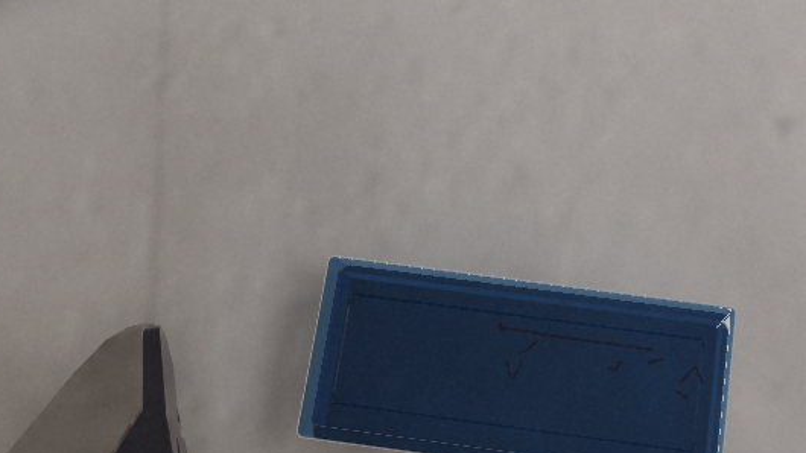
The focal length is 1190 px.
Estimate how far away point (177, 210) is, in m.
0.153
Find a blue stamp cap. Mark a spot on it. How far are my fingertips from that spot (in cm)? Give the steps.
Where the fingertips would meet: at (555, 351), depth ~ 12.0 cm
Blue stamp cap: at (648, 394), depth ~ 13.6 cm
Forward = object depth - fingertip depth = 13.6 - 12.0 = 1.6 cm
Right of the fingertips ~ 1.1 cm
Down from the fingertips ~ 0.8 cm
Total distance = sqrt(forward**2 + right**2 + down**2) = sqrt(1.6**2 + 1.1**2 + 0.8**2) = 2.1 cm
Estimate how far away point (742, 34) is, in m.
0.158
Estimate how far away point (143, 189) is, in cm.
15.4
